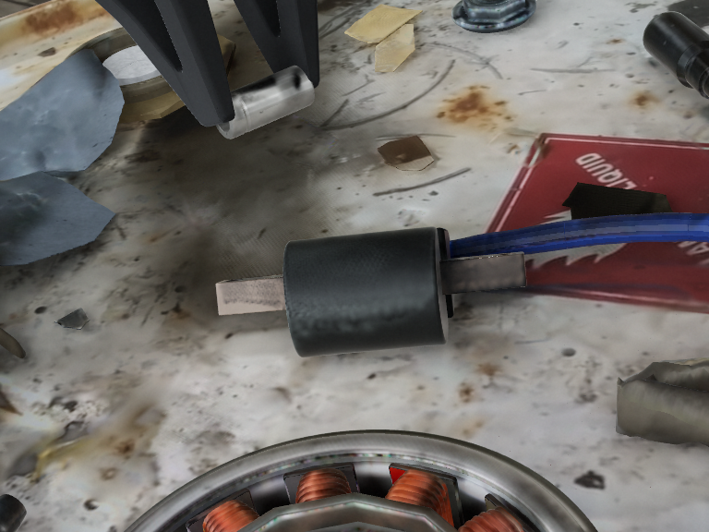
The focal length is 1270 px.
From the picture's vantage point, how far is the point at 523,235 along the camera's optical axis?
385 millimetres

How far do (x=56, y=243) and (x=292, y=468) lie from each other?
0.628 feet

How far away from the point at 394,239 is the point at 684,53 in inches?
6.35

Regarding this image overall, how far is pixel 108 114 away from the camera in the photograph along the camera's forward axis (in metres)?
0.52

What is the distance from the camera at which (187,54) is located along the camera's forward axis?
290 mm

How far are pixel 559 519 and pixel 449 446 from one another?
0.107 feet

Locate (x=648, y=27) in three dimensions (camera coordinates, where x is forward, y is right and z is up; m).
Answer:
(0.486, 0.112, 0.091)

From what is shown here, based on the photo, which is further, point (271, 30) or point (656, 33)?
point (656, 33)

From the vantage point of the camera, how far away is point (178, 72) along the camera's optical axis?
0.30 meters

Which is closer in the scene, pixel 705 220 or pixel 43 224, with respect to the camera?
pixel 705 220

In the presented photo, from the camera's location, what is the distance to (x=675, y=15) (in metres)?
0.48

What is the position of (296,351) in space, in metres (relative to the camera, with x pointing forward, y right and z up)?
(0.370, -0.017, -0.025)

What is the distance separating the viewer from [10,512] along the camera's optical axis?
32.6 cm

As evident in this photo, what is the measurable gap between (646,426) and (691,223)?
7.0cm

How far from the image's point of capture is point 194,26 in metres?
0.28

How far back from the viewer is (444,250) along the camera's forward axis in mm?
375

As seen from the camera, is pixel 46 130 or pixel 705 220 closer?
pixel 705 220
